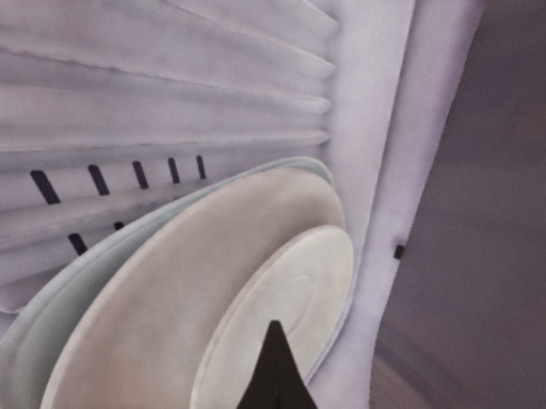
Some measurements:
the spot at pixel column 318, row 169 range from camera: 11.3 cm.
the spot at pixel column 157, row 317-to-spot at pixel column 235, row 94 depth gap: 2.3 cm.
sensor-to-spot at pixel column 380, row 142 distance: 12.7 cm.
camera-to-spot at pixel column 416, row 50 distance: 10.6 cm.
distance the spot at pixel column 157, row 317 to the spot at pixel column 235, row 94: 11.3 cm.
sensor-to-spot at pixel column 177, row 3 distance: 6.6 cm.
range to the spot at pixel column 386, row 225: 14.9 cm.
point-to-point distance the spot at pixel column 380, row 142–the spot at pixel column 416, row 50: 5.7 cm.
